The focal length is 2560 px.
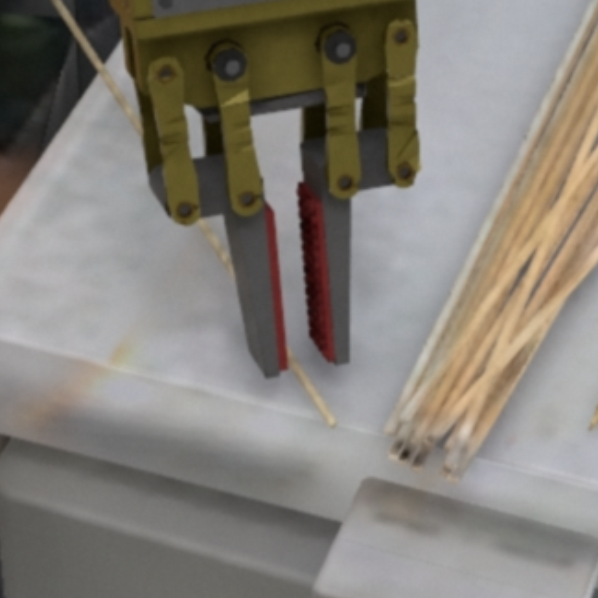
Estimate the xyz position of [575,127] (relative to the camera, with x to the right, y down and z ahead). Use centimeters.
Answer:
(10.1, -6.3, 93.6)

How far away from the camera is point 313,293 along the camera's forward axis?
0.830 m

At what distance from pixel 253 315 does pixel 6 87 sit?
0.226 m

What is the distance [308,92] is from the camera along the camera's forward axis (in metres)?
0.795

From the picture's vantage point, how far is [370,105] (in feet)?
2.716

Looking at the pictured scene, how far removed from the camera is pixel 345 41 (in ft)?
2.569

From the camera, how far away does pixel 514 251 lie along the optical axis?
0.883 metres

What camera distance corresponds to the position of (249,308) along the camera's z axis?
823mm

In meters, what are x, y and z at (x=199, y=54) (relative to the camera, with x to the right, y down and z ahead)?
(-0.030, -0.074, 0.778)

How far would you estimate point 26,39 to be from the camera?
1025mm

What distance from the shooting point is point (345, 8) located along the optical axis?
30.92 inches

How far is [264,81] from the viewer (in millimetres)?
787

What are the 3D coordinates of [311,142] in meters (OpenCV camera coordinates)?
(0.004, -0.050, 0.822)

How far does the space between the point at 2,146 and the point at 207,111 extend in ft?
0.678
